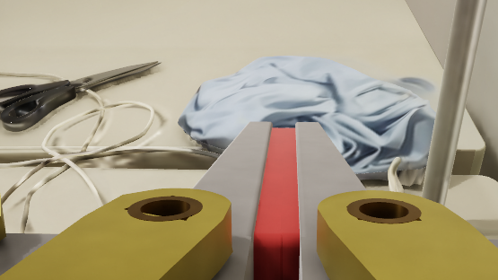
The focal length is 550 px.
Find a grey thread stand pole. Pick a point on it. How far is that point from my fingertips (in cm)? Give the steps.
Where the fingertips would meet: pixel (283, 181), depth ≈ 10.9 cm
Grey thread stand pole: pixel (462, 66), depth ≈ 32.8 cm
Ahead = object depth − fingertip depth = 32.8 − 10.9 = 21.9 cm
Right of the fingertips ≈ 10.7 cm
Down from the fingertips ≈ -6.5 cm
Distance = √(ahead² + right² + down²) = √(21.9² + 10.7² + (-6.5)²) = 25.2 cm
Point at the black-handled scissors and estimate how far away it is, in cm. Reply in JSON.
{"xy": [40, 100], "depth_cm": 55.7}
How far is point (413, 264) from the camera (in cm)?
3.5
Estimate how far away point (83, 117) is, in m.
0.553
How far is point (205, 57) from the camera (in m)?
0.675
